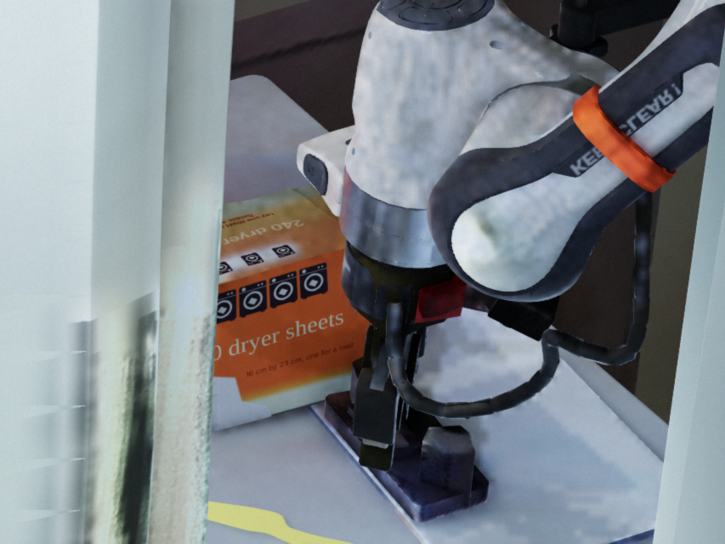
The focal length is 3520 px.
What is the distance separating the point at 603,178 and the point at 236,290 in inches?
19.16

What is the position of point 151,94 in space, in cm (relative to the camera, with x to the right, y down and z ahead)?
(-7.4, -6.2, 122.8)

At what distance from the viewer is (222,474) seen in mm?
2472

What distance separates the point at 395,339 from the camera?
222.4 cm

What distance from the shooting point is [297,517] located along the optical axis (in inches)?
96.01

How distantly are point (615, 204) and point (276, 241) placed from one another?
497mm

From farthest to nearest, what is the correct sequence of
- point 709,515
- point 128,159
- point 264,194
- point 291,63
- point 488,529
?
1. point 291,63
2. point 264,194
3. point 488,529
4. point 128,159
5. point 709,515

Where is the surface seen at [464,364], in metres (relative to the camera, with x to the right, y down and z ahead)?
(0.075, 0.068, 2.590)

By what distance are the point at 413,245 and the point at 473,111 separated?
0.334 feet

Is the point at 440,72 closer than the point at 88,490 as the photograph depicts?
No

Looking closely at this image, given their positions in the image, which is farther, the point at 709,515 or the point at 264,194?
the point at 264,194

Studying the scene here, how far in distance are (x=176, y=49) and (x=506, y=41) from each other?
0.878 metres

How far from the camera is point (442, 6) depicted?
211.7 cm

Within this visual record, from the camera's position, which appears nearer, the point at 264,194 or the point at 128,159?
the point at 128,159

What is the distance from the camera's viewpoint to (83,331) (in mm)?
1261

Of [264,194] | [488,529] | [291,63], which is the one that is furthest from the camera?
[291,63]

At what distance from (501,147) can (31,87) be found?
0.885 meters

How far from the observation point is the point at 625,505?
2.460 metres

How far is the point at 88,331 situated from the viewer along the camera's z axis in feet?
4.138

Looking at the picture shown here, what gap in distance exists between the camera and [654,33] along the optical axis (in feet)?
11.277

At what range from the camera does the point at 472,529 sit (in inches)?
95.69

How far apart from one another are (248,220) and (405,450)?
20.2 centimetres

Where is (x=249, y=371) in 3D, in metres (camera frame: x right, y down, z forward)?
(-0.080, 0.070, 2.495)
